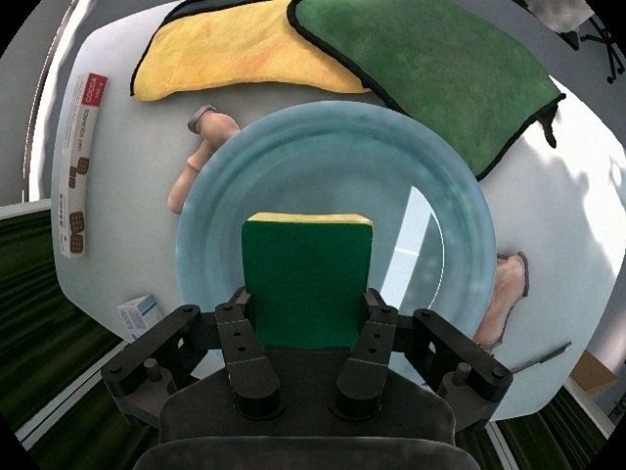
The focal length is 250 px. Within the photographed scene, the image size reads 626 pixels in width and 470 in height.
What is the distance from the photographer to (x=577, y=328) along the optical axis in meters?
0.245

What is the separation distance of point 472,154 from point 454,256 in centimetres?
11.5

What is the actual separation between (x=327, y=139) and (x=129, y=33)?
0.417 metres

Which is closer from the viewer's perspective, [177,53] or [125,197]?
[177,53]

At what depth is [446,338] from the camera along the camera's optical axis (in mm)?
81

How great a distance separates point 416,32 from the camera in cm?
18.9

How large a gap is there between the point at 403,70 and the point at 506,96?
130 mm

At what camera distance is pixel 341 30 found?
0.189m

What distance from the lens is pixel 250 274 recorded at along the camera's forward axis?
12.2cm

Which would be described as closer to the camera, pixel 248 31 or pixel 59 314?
pixel 248 31

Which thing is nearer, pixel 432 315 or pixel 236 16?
pixel 432 315

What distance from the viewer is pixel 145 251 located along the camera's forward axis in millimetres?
294

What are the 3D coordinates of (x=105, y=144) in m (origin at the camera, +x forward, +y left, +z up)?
(0.272, 0.325, 0.141)

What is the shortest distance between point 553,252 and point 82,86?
28.98 inches

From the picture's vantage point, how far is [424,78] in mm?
201

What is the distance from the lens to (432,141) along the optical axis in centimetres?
13.9

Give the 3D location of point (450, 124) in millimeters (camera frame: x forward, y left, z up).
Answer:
(209, -141, 113)

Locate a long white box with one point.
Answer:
(84, 99)
